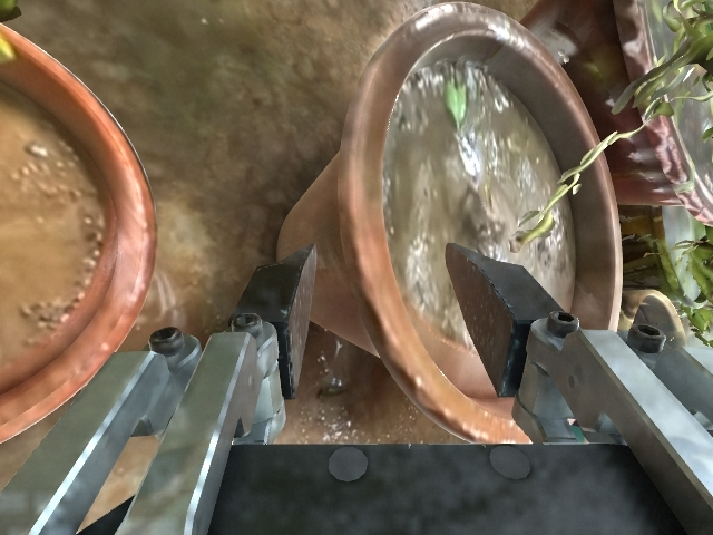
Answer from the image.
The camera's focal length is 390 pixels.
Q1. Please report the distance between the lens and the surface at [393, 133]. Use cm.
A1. Approximately 21.9 centimetres.

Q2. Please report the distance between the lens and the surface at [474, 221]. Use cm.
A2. Approximately 24.7 centimetres.

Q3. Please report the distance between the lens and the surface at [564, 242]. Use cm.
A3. Approximately 31.7 centimetres.

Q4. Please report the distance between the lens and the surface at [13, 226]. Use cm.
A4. Approximately 18.7 centimetres.

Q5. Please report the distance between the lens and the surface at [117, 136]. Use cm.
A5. Approximately 19.2 centimetres.

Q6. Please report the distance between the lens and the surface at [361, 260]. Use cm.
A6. Approximately 16.6 centimetres.

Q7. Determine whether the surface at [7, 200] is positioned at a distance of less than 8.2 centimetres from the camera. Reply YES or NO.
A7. NO.

